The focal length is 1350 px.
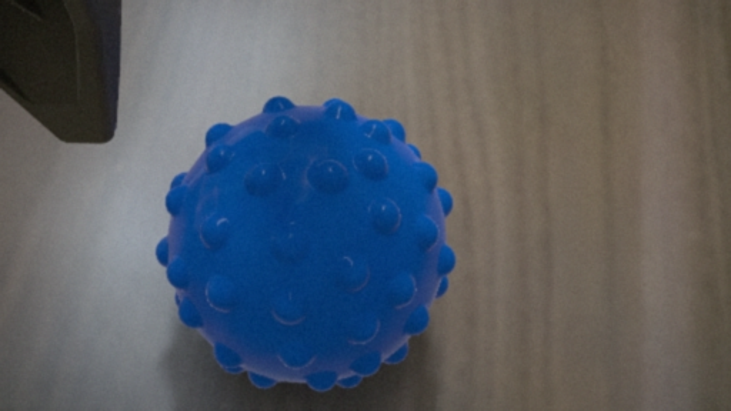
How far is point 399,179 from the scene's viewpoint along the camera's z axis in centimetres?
26.8

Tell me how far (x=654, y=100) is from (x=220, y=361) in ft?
0.479

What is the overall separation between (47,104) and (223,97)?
127mm

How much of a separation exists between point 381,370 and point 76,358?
68 millimetres

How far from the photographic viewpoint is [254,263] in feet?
0.846

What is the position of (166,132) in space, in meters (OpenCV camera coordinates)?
(-0.049, -0.018, 0.331)

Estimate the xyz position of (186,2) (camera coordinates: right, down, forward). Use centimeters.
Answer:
(-4.7, -5.3, 35.3)

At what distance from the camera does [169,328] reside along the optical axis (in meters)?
0.303

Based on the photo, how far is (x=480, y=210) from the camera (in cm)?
33.0

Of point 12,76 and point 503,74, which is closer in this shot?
point 12,76

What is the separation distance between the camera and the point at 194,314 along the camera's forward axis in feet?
0.889

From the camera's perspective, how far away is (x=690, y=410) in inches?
12.14

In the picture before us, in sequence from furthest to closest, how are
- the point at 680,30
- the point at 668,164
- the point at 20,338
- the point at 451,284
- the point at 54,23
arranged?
1. the point at 680,30
2. the point at 668,164
3. the point at 451,284
4. the point at 20,338
5. the point at 54,23

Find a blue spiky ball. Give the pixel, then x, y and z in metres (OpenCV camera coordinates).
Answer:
[294, 267], at (-0.013, 0.012, 0.257)

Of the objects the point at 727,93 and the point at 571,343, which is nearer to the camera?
the point at 571,343

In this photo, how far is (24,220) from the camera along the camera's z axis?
12.33 inches

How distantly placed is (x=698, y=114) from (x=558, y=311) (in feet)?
0.243

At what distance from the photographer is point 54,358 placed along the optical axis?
296mm
